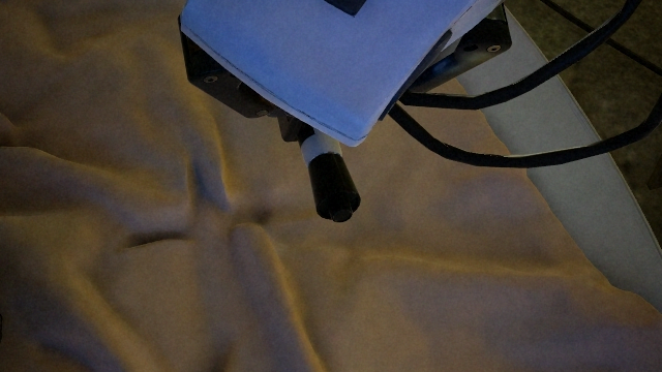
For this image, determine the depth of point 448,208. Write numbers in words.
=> twenty-four inches
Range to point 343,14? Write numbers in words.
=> fourteen inches
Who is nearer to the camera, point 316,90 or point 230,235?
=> point 316,90
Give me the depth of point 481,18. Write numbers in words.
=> fifteen inches
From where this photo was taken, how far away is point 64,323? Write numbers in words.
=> twenty inches
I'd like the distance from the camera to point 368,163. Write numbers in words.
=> twenty-five inches
